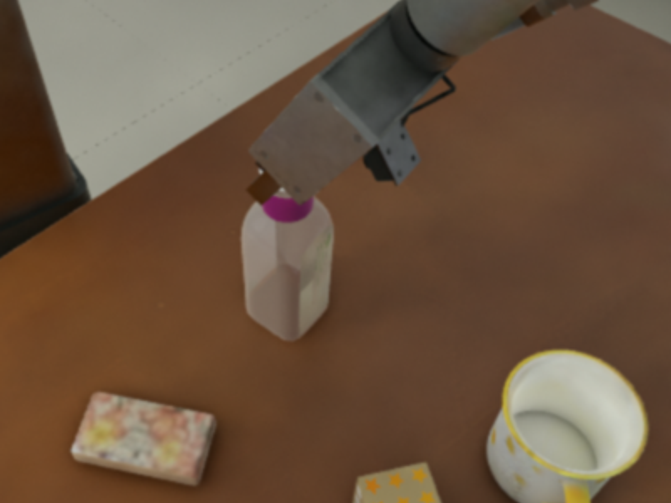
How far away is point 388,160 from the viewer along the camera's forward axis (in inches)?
18.96

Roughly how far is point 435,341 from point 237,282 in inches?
7.38

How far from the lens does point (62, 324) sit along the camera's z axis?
2.287 ft

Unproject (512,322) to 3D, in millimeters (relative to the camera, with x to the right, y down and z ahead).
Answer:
(157, 64, 724)

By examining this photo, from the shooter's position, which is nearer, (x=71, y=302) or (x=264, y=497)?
(x=264, y=497)

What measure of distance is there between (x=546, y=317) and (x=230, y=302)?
28.4cm

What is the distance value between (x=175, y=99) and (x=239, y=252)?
4.263 ft

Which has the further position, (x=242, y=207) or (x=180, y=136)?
(x=180, y=136)

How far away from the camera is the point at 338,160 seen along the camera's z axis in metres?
0.404

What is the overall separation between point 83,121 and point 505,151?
1.331 metres

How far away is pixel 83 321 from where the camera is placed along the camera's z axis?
2.298 ft

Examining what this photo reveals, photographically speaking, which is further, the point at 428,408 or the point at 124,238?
the point at 124,238

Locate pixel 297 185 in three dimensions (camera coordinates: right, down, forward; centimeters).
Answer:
(-2.1, -3.7, 43.9)

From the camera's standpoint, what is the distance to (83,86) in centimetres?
197.7

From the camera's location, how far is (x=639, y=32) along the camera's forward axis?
984 millimetres

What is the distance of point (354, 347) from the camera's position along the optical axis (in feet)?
2.294

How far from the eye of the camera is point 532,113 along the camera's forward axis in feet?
2.925
